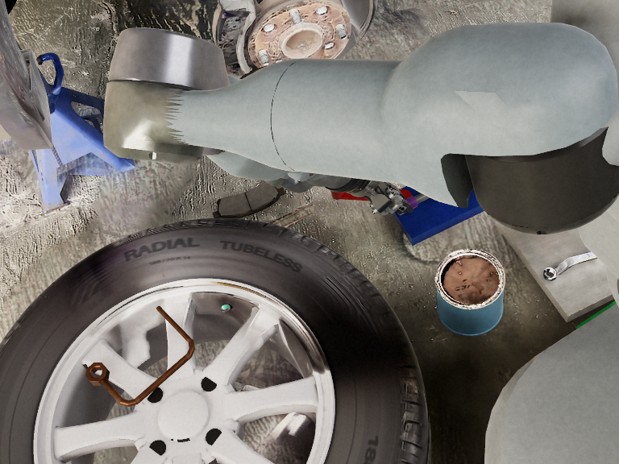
Question: What distance is the blue tin at (480,279) from the camera at in centimeters?
Answer: 125.7

Question: camera to the silver ring spanner at (575,261) distance pls
I need it in centimeters.
Answer: 128.8

Question: Between point (129,80) and point (228,64), which is nearer the lens?
Answer: point (129,80)

Question: Work out how far the rusty brown pipe at (172,370) is from the blue tin at (480,279). I need it in centimeters.
Answer: 45.7

Question: What is the depth value of the rusty brown pipe at (172,370) in centimeters?
Answer: 113.9

Question: does point (313,343) sit further than 60 centimetres away from the lens
(Y/N)
Answer: Y.

Question: How far back is point (187,276) relative to point (558,367), as seen by the camera in centimeters?
Answer: 24.3

Question: How far away does point (155,447) sit from the point where this was shot in centimeters?
Answer: 109.7

